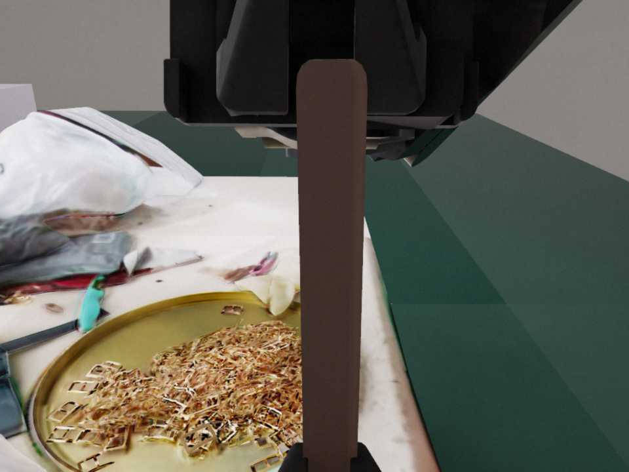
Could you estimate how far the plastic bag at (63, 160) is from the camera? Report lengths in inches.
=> 34.9 inches.
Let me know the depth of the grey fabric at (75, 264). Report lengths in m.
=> 0.797 metres.
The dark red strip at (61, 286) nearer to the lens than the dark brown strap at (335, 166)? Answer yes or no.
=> No.
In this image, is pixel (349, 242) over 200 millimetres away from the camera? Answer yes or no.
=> No.
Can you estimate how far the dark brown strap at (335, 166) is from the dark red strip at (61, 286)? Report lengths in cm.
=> 78.7 centimetres.
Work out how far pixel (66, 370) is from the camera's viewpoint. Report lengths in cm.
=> 56.8 centimetres.
